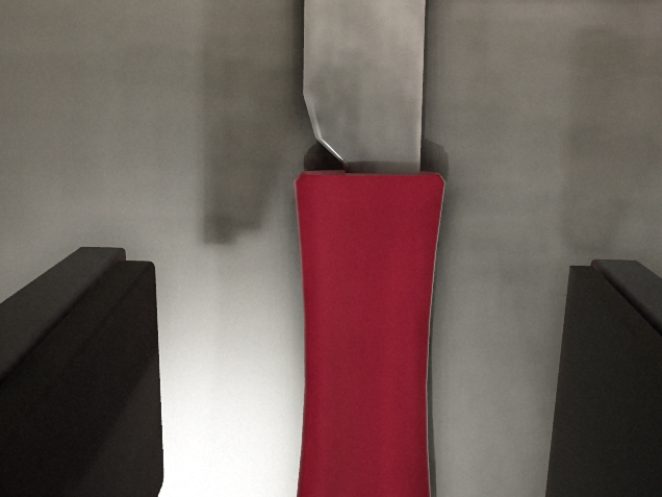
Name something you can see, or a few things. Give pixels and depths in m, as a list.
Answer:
- red handled knife [376, 377]: 0.098 m

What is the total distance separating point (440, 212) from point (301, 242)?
0.056 feet

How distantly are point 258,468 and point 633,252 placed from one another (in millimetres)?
57

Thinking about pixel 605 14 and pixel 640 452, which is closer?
pixel 640 452

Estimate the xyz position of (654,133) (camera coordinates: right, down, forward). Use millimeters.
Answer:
(39, -14, 98)

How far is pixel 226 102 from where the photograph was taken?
0.098 metres

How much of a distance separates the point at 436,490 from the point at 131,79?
2.63 inches

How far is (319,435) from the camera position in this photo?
0.099m

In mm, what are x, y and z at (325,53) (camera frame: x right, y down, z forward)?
(-1, -22, 92)

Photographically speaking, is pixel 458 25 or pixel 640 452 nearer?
pixel 640 452

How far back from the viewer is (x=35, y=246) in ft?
0.335

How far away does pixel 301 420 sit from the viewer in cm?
10.7

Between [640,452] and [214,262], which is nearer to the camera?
[640,452]

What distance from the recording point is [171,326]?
104 mm

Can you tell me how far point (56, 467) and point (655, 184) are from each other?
0.259 ft

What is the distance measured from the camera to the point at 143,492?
0.069 m

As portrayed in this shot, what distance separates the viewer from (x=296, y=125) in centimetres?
9.8

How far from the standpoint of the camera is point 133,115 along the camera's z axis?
0.098 metres
